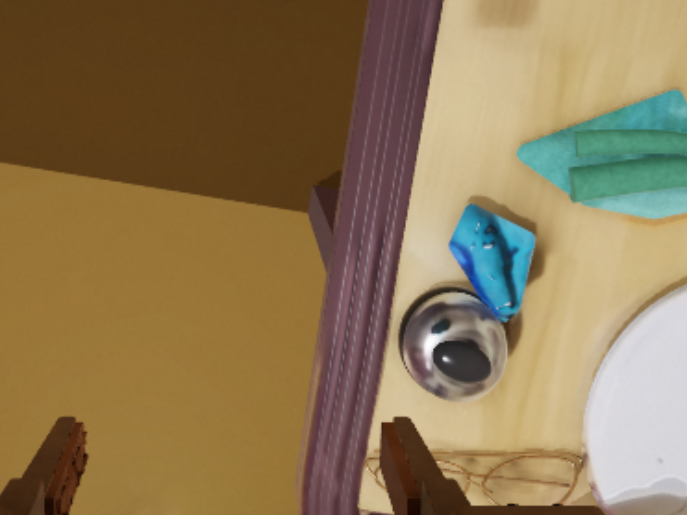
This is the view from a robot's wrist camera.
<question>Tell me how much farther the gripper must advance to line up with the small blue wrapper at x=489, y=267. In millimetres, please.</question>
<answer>Estimated 342 millimetres.</answer>
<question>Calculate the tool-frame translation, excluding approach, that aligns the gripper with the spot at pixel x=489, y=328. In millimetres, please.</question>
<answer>Move 163 millimetres right and 99 millimetres down.</answer>
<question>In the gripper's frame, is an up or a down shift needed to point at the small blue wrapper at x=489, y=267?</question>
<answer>Go down.</answer>
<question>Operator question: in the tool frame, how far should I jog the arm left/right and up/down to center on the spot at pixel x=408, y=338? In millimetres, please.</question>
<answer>You'd move 111 millimetres right and 108 millimetres down.</answer>
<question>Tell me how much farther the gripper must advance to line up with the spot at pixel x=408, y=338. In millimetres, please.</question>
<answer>Estimated 345 millimetres.</answer>
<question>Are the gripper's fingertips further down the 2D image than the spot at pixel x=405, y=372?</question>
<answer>Yes.</answer>
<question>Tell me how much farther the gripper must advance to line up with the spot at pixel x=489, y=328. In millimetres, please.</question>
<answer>Estimated 339 millimetres.</answer>
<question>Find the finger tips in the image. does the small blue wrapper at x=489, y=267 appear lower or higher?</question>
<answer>In the image, the small blue wrapper at x=489, y=267 appears higher than the finger tips.</answer>
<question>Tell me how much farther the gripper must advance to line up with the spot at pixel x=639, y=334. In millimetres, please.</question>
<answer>Estimated 348 millimetres.</answer>
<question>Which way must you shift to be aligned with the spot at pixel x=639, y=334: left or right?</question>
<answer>I'd say right.</answer>
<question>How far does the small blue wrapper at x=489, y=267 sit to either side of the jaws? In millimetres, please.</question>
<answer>Maybe 161 millimetres right.</answer>
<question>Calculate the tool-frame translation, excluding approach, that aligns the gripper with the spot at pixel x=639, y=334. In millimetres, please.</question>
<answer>Move 264 millimetres right and 106 millimetres down.</answer>
